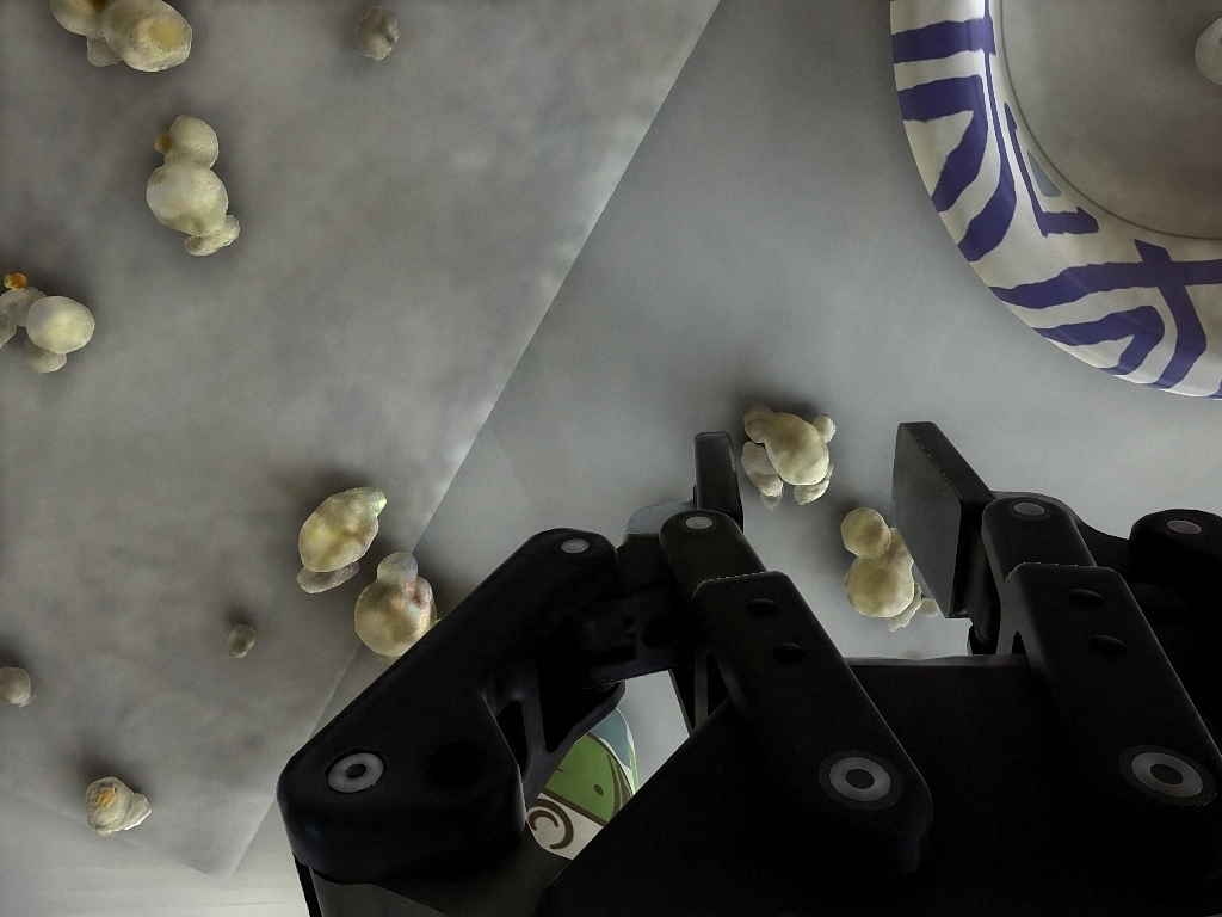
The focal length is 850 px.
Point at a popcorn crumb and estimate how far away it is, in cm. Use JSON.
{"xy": [380, 22], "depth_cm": 16.1}
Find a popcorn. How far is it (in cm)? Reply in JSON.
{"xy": [862, 529], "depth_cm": 19.4}
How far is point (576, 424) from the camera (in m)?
0.200
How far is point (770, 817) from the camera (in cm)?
7.7
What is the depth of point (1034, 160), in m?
0.164
